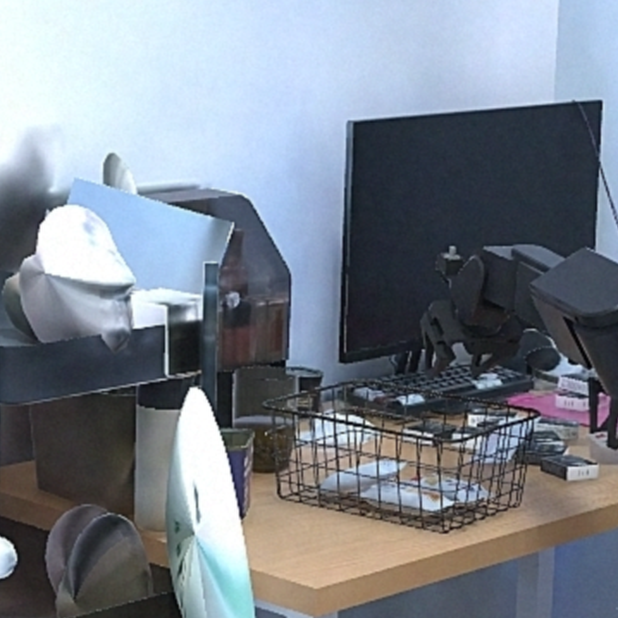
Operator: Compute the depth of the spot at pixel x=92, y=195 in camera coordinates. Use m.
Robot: 3.04
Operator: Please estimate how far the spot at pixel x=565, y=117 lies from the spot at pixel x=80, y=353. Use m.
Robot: 1.28
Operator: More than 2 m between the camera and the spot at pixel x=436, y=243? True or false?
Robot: True.
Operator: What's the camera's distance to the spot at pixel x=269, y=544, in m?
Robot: 2.86
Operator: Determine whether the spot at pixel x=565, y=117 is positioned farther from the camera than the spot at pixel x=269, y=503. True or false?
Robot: True.
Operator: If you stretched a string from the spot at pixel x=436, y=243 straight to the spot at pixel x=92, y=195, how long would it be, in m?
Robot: 0.63
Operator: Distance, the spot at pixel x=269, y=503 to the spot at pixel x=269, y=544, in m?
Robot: 0.18
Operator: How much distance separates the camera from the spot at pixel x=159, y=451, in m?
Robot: 2.88
